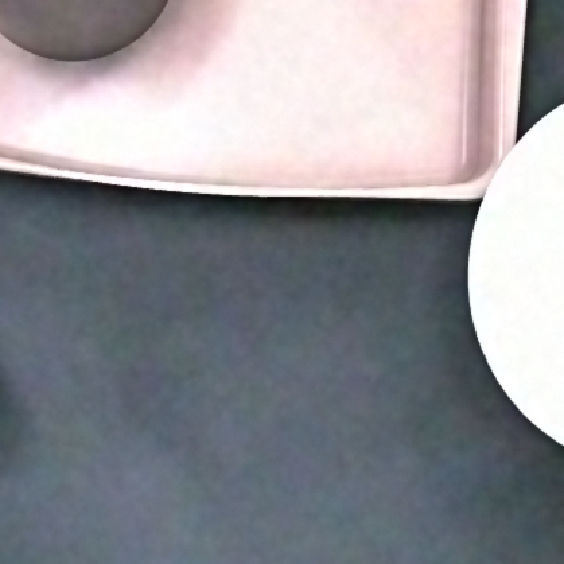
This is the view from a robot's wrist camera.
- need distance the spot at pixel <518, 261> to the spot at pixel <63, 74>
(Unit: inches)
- They're about 5.0 inches apart.
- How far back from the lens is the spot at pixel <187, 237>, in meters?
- I'd say 0.176 meters.
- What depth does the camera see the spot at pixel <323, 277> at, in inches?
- Close to 6.8 inches.
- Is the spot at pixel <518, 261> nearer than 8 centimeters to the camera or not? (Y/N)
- N
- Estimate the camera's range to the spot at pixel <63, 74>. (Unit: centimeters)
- It's 18.0 centimeters away.
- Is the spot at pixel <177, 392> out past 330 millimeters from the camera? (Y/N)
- N
